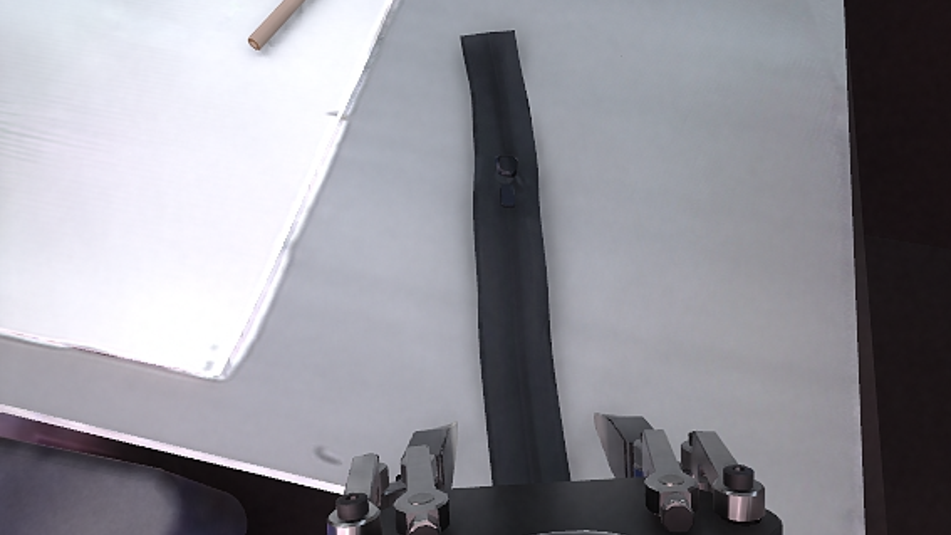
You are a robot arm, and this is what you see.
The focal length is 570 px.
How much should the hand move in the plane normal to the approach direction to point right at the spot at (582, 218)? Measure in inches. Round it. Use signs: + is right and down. 1, -3
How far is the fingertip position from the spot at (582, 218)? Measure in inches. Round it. 4
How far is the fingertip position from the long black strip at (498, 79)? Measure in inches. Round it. 8
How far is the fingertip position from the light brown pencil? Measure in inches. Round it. 11
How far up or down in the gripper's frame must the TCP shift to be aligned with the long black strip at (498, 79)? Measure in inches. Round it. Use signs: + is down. -6
